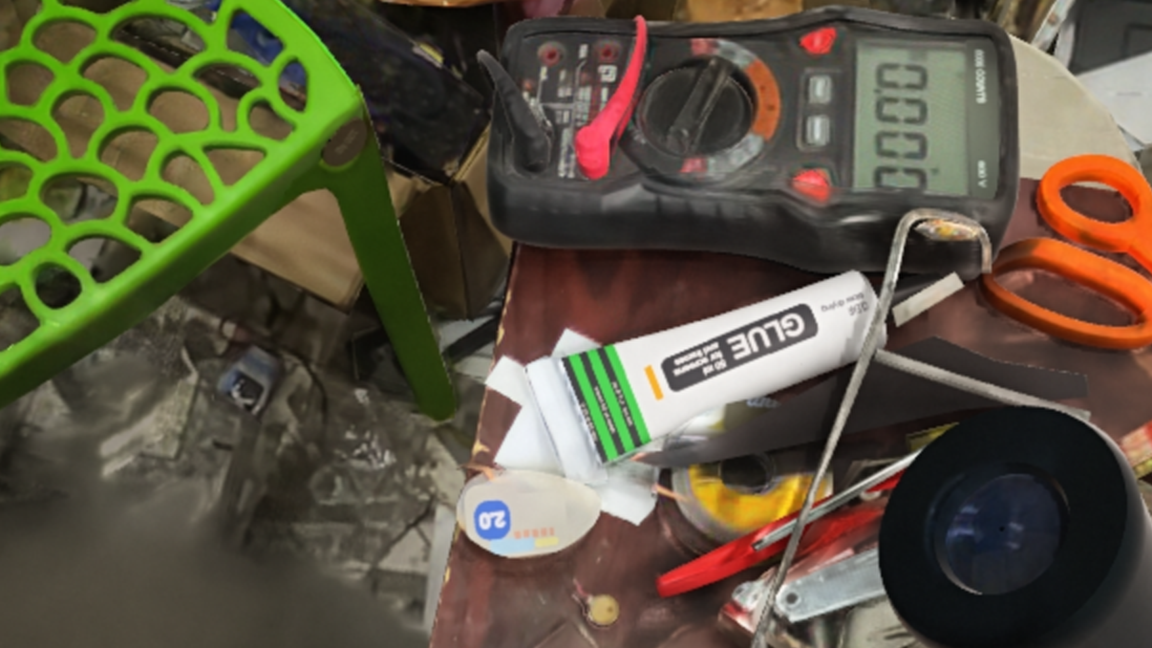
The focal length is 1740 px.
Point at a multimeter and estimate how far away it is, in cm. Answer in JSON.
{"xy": [812, 115], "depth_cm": 60.1}
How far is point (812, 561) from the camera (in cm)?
55.9
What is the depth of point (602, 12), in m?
1.373
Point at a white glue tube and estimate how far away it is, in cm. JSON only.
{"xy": [814, 318], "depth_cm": 60.0}
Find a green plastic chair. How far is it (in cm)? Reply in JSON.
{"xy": [348, 167], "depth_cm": 109.6}
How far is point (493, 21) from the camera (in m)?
1.477
